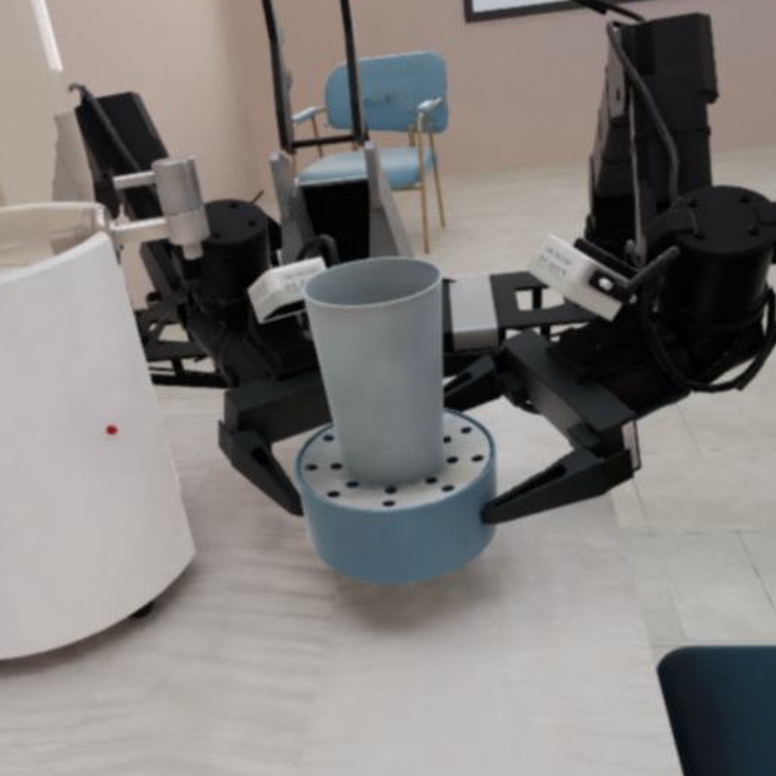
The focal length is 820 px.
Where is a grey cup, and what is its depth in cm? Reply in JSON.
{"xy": [380, 319], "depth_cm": 40.3}
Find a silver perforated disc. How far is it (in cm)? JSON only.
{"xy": [481, 445], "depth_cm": 47.9}
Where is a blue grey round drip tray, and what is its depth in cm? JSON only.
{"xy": [364, 531], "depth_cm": 44.0}
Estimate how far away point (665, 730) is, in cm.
40.4
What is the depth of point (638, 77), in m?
0.564
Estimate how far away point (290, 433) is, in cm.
57.0
